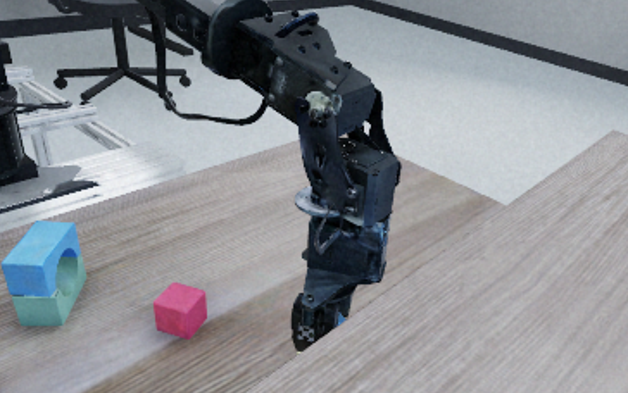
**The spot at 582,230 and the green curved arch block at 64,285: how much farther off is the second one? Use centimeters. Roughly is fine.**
11 cm behind.

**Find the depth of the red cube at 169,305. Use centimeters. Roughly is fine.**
About 43 cm from the camera.

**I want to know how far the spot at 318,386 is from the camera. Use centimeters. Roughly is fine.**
Close to 23 cm.

